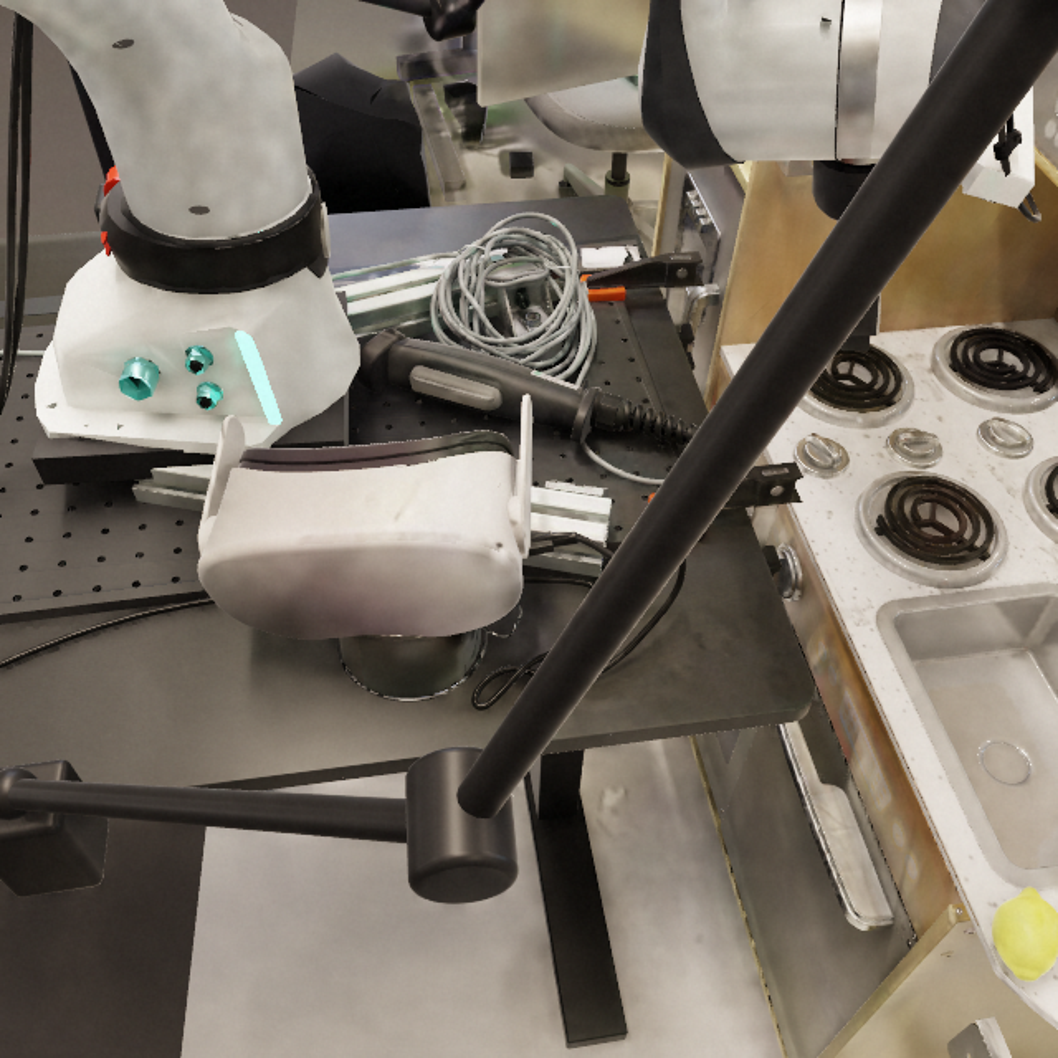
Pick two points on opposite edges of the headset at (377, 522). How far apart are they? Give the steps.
Physical span ≈ 18.9 cm
Opposite edges: (198, 535), (530, 512)
Span in pixels = √((530 − 198)² + (535 − 512)²) = 333 px
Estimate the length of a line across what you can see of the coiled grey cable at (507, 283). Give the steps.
Physical span ≈ 12.0 cm
Opposite edges: (448, 265), (589, 308)
Span in pixels = √((589 − 448)² + (308 − 265)²) = 147 px
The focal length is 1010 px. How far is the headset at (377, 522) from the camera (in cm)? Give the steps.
Depth = focal length × physical span ÷ span in pixels = 1010 × 18.9 ÷ 333 = 57.3 cm
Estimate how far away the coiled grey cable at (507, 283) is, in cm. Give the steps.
Depth = focal length × physical span ÷ span in pixels = 1010 × 12.0 ÷ 147 = 82.4 cm
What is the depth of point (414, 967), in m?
1.193
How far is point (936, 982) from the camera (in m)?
0.806
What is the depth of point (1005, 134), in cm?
61.0
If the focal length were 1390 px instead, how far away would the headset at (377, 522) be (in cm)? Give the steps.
Depth = focal length × physical span ÷ span in pixels = 1390 × 18.9 ÷ 333 = 78.9 cm
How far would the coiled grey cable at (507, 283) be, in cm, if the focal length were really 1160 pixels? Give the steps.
Depth = focal length × physical span ÷ span in pixels = 1160 × 12.0 ÷ 147 = 94.7 cm
